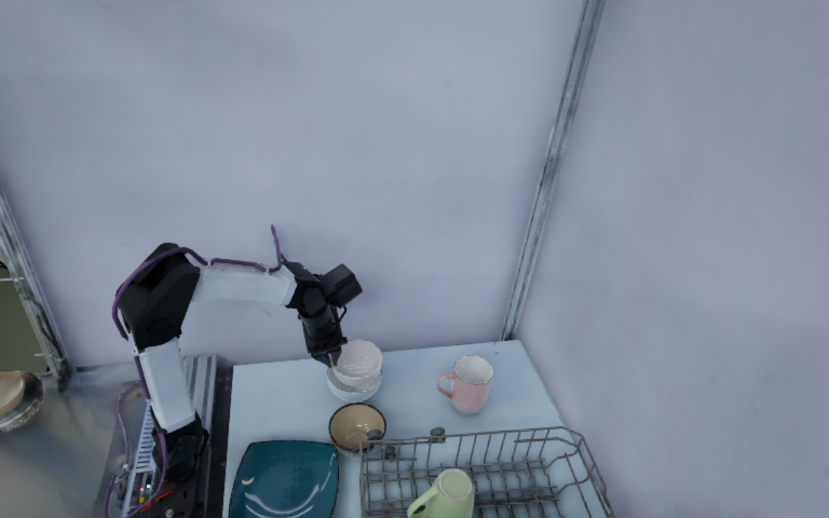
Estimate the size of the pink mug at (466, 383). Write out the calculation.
Physical size ≈ 11.7 cm
Edges: (451, 400), (488, 361)
Size in pixels = √((488 − 451)² + (400 − 361)²) = 54 px
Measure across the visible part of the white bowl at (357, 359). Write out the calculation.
Physical size ≈ 11.2 cm
Edges: (340, 380), (375, 344)
Size in pixels = √((375 − 340)² + (380 − 344)²) = 50 px
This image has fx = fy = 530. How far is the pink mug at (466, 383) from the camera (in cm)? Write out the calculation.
Distance = focal length × physical size ÷ size in pixels = 530 × 11.7 ÷ 54 = 114.8 cm
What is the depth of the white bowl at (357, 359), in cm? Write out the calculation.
Distance = focal length × physical size ÷ size in pixels = 530 × 11.2 ÷ 50 = 118.7 cm
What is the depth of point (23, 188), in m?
0.919
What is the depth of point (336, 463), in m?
1.012
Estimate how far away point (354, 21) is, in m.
0.880
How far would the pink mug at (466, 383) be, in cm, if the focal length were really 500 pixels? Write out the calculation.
Distance = focal length × physical size ÷ size in pixels = 500 × 11.7 ÷ 54 = 108.3 cm
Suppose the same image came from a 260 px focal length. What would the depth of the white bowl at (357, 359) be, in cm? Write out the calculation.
Distance = focal length × physical size ÷ size in pixels = 260 × 11.2 ÷ 50 = 58.2 cm
